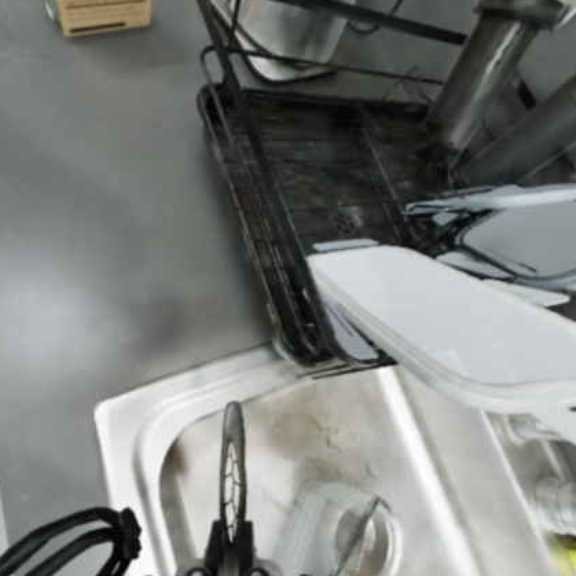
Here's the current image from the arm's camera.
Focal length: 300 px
**The surface at 83,518 — depth? In m, please. A rough figure will do.**
I'd estimate 0.08 m.

**What distance is the tilted black cup near 461,96 from the camera at? In m, please. A rough figure will do.**
0.36 m from the camera.

**How far back from the lens is the surface at 307,439? In m, please. A rough figure will do.**
0.39 m.

**I'd like to know how much farther the container lid near 531,197 is than the plastic lid near 469,345 from where the camera is. In m, please. A rough figure will do.**
Roughly 0.08 m.

**what is distance of the surface at 348,458 to the camera
In m, please. A rough figure will do.**
Approximately 0.41 m.

**Determine whether the surface at 294,19 or the surface at 2,535 is closer to the camera.**
The surface at 294,19 is closest.

**Please tell me the depth of the surface at 319,224 as seen from the camera. In m, please. A rough figure will do.**
The surface at 319,224 sits about 0.35 m away.

